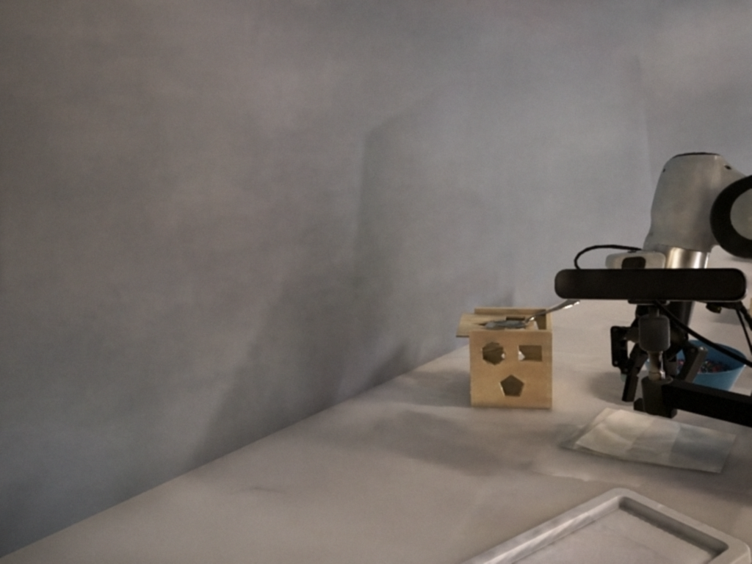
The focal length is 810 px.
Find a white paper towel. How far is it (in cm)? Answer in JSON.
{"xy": [645, 435], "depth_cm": 126.8}
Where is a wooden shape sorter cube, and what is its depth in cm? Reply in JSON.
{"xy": [534, 389], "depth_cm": 138.0}
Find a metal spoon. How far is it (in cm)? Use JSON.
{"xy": [506, 323], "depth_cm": 141.5}
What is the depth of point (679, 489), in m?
1.110
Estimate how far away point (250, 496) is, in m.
1.153
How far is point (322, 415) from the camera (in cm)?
141.2
